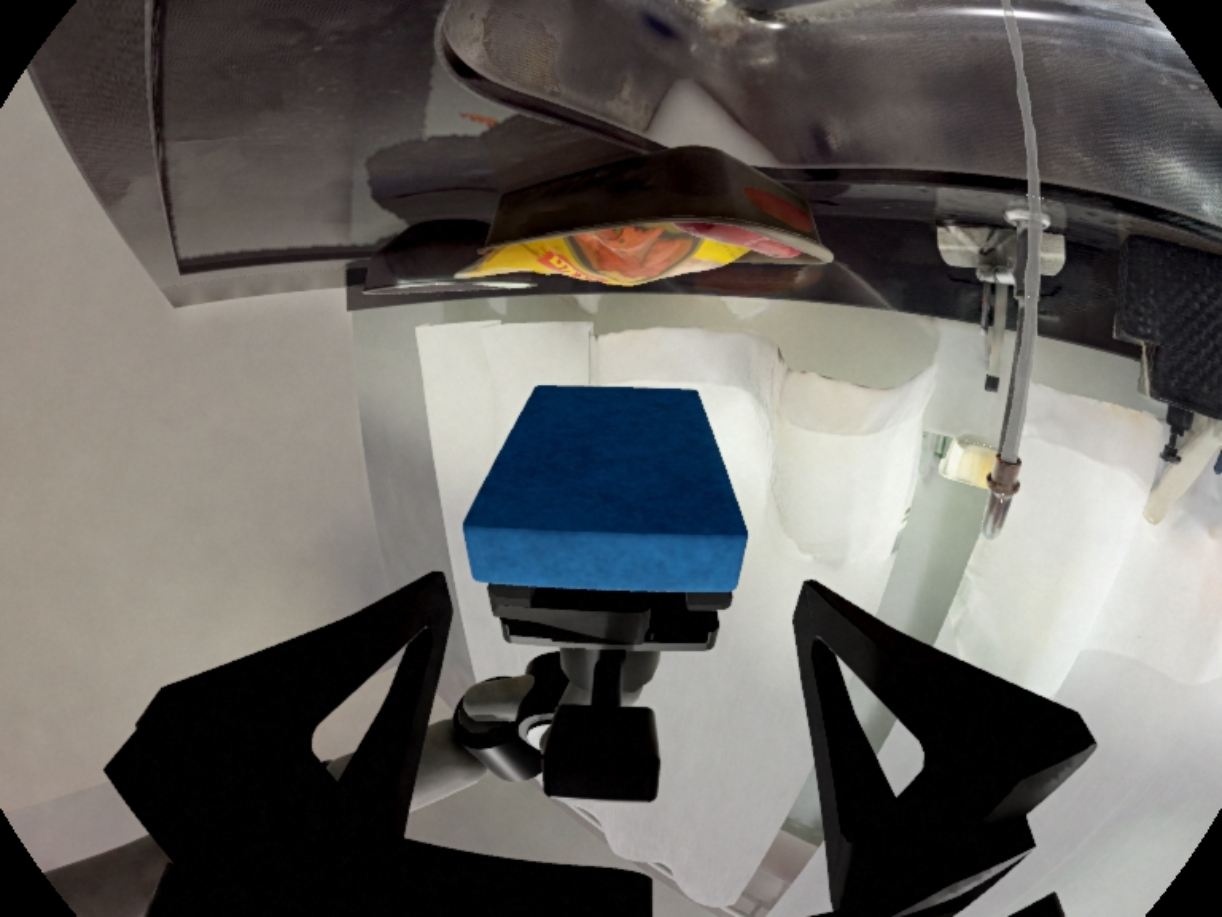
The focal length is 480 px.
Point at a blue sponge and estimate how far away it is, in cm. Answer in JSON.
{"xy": [645, 513], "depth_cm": 12.3}
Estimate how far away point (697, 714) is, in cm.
74.5
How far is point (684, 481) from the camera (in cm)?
13.7
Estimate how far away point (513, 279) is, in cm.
56.7
